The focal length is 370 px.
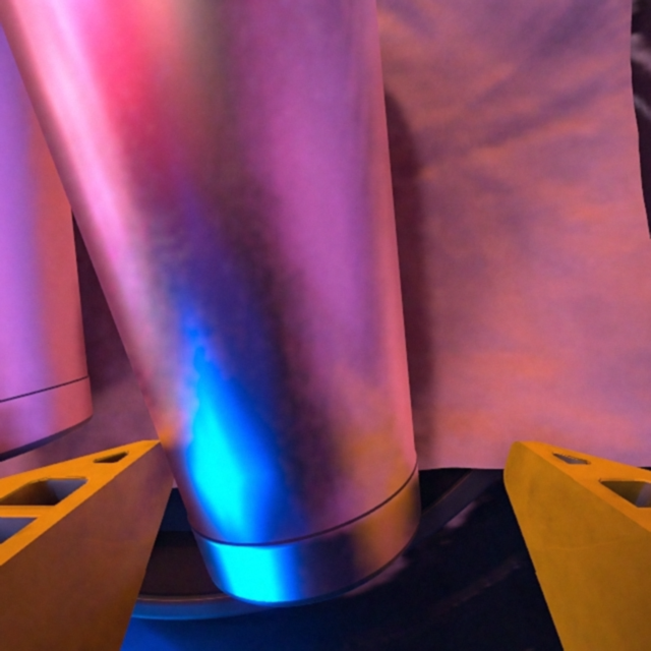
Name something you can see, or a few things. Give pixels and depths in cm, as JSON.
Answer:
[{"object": "wider silver shaker tin", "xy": [290, 452], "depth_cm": 6.8}]

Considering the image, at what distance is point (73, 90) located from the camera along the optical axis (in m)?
0.06

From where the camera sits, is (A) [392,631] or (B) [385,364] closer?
(B) [385,364]

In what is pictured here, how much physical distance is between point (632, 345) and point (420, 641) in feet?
0.41

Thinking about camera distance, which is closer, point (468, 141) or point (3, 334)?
point (3, 334)

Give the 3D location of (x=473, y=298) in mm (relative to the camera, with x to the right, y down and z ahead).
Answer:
(52, -9, 129)

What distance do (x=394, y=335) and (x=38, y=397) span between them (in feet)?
0.32

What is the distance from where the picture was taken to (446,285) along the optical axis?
0.13 meters

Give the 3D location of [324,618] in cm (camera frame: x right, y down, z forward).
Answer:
(0.0, 11.0, 13.9)

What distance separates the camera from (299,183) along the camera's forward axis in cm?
6.4

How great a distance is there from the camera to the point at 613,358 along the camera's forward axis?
105 mm

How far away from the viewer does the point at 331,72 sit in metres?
0.07

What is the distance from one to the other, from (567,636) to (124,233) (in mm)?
115

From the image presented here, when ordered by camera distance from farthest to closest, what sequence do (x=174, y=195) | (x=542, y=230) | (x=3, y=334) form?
(x=542, y=230)
(x=3, y=334)
(x=174, y=195)

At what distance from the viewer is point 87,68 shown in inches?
2.34

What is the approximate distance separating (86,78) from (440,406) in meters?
0.12

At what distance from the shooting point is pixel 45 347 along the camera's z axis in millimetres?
105

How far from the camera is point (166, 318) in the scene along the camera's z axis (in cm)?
6.6
